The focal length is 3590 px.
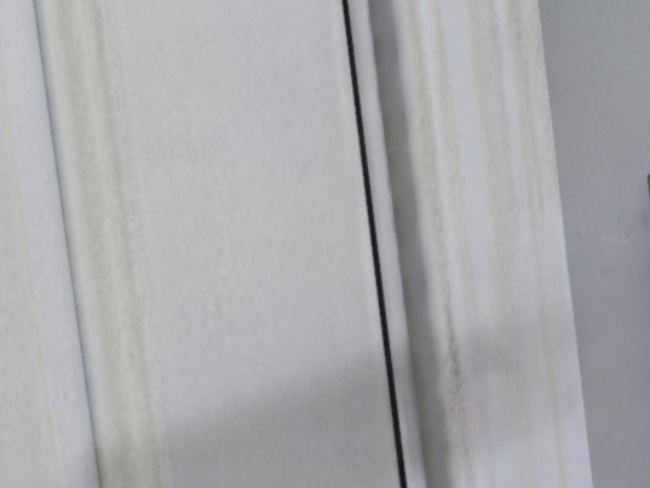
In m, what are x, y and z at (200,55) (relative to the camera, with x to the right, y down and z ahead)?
(-0.037, -0.057, 1.078)

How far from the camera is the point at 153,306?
1.06 m

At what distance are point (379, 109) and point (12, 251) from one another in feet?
0.56

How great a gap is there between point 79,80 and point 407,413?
0.18 meters

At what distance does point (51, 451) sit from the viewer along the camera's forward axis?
1.03m

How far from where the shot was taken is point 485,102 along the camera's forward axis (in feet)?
3.79

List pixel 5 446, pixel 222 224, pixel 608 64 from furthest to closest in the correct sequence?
pixel 608 64, pixel 222 224, pixel 5 446

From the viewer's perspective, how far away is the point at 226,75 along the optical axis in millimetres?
1088

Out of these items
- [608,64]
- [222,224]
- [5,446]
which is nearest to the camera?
[5,446]

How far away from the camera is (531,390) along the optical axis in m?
1.18

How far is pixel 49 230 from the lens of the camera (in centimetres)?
103.9

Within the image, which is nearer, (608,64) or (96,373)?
(96,373)

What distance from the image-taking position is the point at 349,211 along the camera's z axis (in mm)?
1134

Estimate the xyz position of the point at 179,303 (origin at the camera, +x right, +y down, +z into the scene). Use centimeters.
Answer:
(-4.3, 1.8, 107.4)

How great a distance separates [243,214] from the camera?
3.594 feet

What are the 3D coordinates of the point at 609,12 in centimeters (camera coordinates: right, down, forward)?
(9.7, -7.9, 122.2)

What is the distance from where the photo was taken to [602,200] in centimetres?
122.2

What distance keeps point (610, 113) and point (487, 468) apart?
138mm

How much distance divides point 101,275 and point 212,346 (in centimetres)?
4.8

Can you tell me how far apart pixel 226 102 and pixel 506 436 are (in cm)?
16.2

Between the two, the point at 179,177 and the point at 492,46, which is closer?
the point at 179,177

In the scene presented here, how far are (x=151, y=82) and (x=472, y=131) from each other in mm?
135

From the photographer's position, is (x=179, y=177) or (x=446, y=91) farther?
(x=446, y=91)
